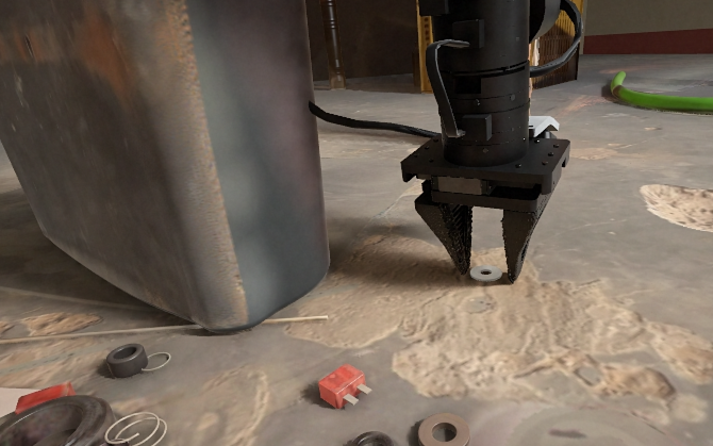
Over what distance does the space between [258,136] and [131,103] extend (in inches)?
2.56

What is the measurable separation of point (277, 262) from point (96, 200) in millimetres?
139

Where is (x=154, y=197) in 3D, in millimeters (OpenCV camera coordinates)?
(-116, -14, 288)

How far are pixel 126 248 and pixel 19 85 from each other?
149 millimetres

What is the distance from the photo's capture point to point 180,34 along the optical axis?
245 millimetres

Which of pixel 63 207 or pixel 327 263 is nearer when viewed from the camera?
pixel 327 263

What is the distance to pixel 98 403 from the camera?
24.0 centimetres

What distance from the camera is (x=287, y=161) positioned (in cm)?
30.7

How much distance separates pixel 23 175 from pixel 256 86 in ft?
1.066

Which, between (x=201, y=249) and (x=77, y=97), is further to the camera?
(x=77, y=97)

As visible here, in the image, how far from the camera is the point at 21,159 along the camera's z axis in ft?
1.503

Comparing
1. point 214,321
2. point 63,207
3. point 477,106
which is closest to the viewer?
point 477,106

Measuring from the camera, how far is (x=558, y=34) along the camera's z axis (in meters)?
1.633

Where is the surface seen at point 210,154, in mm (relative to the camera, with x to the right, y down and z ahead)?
(-79, -37, 268)

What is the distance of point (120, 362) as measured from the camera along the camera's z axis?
280mm

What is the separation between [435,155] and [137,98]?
177mm

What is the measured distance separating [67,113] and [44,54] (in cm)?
3.6

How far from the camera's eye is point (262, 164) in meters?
0.292

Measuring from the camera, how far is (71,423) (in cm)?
24.8

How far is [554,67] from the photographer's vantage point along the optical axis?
0.993 ft

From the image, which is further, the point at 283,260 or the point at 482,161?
the point at 283,260

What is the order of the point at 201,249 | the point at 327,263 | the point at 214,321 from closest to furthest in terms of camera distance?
the point at 201,249
the point at 214,321
the point at 327,263

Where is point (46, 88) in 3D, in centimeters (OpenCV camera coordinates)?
(-20.3, -8.8, 33.9)
